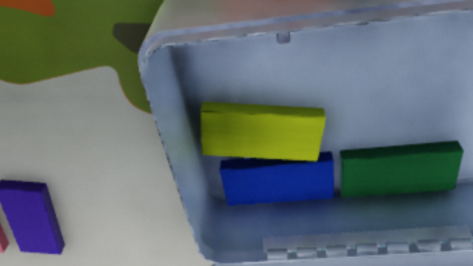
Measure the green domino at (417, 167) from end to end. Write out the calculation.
Actual span ≈ 4.5 cm
Endpoints: (339, 174), (460, 164)
Span in the image = √((460 - 339)² + (174 - 164)²) = 121 px
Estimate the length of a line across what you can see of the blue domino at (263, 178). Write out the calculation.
Actual span ≈ 4.5 cm
Endpoints: (221, 182), (333, 174)
Span in the image = √((333 - 221)² + (182 - 174)²) = 112 px
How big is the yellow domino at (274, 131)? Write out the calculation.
Actual span ≈ 4.5 cm
Endpoints: (200, 128), (323, 134)
Span in the image = √((323 - 200)² + (134 - 128)²) = 123 px
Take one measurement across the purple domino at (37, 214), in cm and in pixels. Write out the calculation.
Actual span ≈ 2.3 cm
Endpoints: (9, 224), (54, 209)
Span in the image = √((54 - 9)² + (224 - 209)²) = 47 px
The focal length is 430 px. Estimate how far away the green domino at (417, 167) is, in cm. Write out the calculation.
Depth = focal length · actual span / span in the image = 430 · 4.5 / 121 = 16.0 cm
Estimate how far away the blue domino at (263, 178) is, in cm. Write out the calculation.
Depth = focal length · actual span / span in the image = 430 · 4.5 / 112 = 17.3 cm
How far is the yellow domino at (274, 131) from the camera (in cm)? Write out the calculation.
Depth = focal length · actual span / span in the image = 430 · 4.5 / 123 = 15.7 cm
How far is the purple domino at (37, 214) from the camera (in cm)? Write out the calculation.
Depth = focal length · actual span / span in the image = 430 · 2.3 / 47 = 21.0 cm
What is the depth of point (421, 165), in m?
0.165
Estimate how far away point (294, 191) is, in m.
0.177
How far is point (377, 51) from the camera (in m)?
0.144
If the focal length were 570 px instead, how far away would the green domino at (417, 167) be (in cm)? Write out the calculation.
Depth = focal length · actual span / span in the image = 570 · 4.5 / 121 = 21.2 cm
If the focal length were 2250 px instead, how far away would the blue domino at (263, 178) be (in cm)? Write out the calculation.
Depth = focal length · actual span / span in the image = 2250 · 4.5 / 112 = 90.4 cm
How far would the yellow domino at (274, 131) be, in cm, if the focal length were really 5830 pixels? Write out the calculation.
Depth = focal length · actual span / span in the image = 5830 · 4.5 / 123 = 213.3 cm
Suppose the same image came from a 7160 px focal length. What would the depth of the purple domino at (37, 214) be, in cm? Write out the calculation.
Depth = focal length · actual span / span in the image = 7160 · 2.3 / 47 = 350.4 cm
